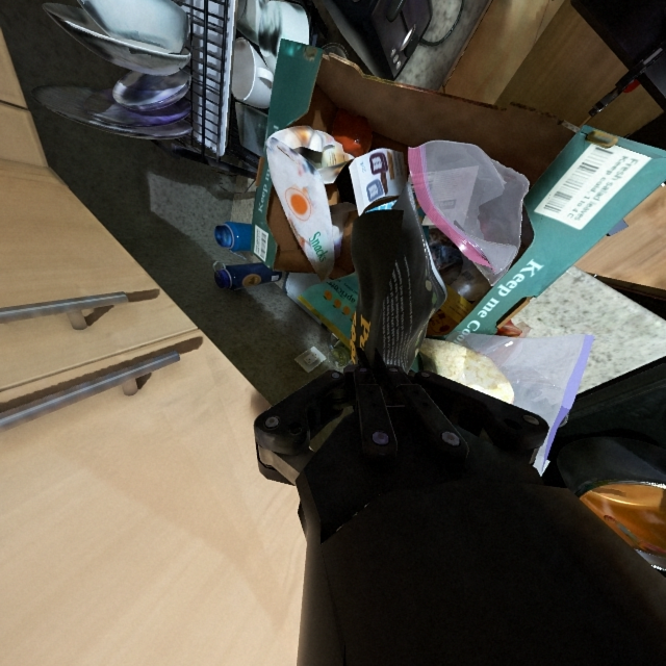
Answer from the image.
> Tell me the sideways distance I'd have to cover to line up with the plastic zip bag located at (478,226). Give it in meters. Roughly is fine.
Right by 0.27 meters.
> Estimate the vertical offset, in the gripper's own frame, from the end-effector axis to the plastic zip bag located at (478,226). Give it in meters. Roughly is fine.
Up by 0.15 meters.
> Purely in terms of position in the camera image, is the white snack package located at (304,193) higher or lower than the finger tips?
Higher.
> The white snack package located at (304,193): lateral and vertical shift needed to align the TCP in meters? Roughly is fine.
Left by 0.08 meters and up by 0.21 meters.
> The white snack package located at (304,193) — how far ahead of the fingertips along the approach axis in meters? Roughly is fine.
0.30 meters.
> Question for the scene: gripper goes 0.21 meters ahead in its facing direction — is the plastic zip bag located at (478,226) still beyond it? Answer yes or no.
Yes.
